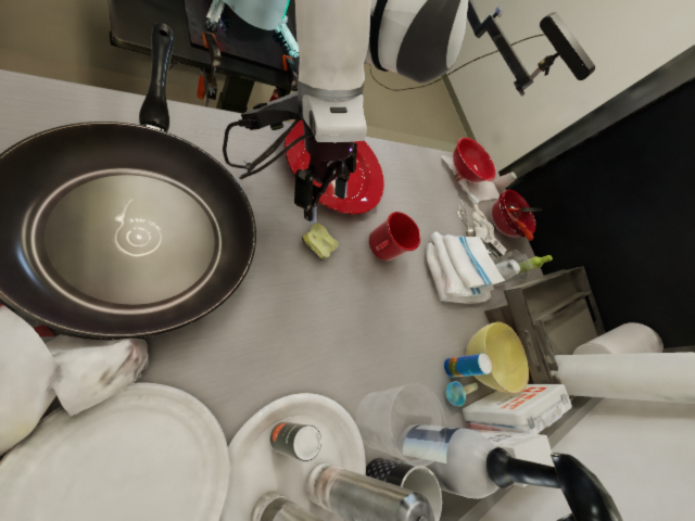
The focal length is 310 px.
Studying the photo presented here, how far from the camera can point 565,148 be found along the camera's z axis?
103.4 cm

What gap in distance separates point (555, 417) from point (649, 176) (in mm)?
740

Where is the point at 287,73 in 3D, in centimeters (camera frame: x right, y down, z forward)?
(-17.0, -52.7, 88.4)

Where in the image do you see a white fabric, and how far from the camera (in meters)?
(483, 233), 0.939 meters

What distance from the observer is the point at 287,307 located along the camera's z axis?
21.66 inches

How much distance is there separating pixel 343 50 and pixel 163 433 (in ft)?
1.683

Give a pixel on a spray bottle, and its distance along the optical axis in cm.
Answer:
(469, 471), 44.7 cm

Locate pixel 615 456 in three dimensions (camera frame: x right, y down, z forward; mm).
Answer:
(471, 345, 553)

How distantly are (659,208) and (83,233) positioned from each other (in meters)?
1.301

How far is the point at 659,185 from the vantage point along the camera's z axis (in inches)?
33.91

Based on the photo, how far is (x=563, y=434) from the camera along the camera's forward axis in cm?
67.5

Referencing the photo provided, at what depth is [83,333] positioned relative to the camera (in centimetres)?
34.8

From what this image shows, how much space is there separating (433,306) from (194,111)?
64.8cm

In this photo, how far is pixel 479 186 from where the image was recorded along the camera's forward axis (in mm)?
1061

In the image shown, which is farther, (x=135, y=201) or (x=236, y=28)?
(x=236, y=28)

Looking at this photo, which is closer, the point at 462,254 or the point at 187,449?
the point at 187,449

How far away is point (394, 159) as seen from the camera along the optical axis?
875mm

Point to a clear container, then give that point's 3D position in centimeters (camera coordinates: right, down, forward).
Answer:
(411, 427), at (11.1, 29.1, 54.8)

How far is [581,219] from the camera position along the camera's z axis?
1014mm

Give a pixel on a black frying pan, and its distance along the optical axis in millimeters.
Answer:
(156, 226), 480 millimeters

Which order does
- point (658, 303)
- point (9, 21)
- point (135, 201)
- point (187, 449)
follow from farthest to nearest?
point (9, 21)
point (658, 303)
point (135, 201)
point (187, 449)

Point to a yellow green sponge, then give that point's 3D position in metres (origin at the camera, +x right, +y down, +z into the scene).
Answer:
(321, 246), at (-0.050, -0.027, 0.617)
